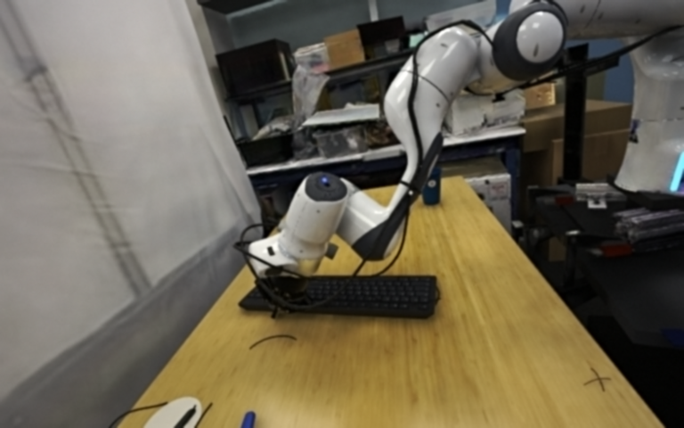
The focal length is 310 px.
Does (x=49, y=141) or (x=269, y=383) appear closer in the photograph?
(x=269, y=383)

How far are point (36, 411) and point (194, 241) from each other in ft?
2.204

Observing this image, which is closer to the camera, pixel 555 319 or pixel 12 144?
pixel 555 319

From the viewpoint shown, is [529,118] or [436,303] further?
[529,118]

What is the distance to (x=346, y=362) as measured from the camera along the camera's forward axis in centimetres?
53.0

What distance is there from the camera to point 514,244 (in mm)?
763

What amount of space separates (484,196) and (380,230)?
41.72 inches

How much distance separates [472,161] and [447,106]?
1224mm

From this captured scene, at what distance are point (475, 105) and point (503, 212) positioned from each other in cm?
54.7

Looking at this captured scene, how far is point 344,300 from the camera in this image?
657 millimetres

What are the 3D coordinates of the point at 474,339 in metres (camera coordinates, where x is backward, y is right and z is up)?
(-0.522, 0.224, -0.212)

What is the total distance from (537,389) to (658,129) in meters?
0.543

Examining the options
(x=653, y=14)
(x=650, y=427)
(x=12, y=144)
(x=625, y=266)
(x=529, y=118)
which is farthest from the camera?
(x=529, y=118)

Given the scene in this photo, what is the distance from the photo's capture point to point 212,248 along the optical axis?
1.343 metres

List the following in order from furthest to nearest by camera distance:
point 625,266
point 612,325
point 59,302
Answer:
point 612,325 > point 59,302 > point 625,266

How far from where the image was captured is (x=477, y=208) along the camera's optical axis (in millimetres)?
1001

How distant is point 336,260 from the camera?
2.841 ft

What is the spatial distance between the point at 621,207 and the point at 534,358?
1.780 ft

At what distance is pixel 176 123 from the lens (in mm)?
1238

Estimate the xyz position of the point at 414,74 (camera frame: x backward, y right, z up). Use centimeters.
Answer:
(-50.4, 11.8, 22.7)

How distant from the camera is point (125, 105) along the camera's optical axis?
100.3 centimetres

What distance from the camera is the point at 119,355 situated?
84.8 cm

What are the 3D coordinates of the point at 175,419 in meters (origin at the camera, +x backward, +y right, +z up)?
(-0.491, -0.265, -0.326)
